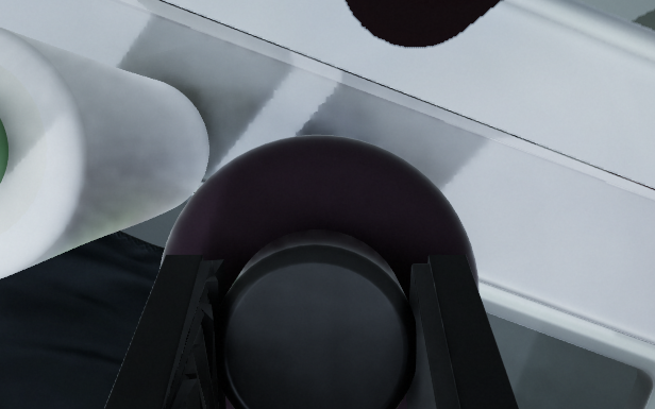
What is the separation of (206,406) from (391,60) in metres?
0.118

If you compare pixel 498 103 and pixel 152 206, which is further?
pixel 152 206

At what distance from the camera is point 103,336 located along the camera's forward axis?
37.7 centimetres

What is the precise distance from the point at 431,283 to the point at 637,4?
0.184 ft

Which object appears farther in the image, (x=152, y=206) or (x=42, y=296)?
(x=42, y=296)

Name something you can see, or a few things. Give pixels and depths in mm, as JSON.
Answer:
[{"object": "white hair cream bottle", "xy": [48, 98], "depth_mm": 178}]

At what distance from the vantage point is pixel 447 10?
120mm

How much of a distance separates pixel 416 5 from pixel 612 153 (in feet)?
0.403

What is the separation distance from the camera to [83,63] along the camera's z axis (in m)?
0.220

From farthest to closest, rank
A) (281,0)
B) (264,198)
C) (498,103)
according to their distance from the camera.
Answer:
(498,103) > (281,0) > (264,198)

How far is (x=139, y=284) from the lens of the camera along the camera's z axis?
0.375 metres

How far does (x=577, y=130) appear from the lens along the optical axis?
0.202 metres

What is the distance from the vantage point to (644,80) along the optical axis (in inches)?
4.58

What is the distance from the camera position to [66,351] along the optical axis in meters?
0.378

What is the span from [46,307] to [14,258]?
20.9 centimetres

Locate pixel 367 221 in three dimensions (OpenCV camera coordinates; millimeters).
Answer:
(8, 3, 146)

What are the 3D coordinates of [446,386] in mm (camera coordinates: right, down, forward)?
(16, 25, 102)

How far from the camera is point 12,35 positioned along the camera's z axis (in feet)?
0.593
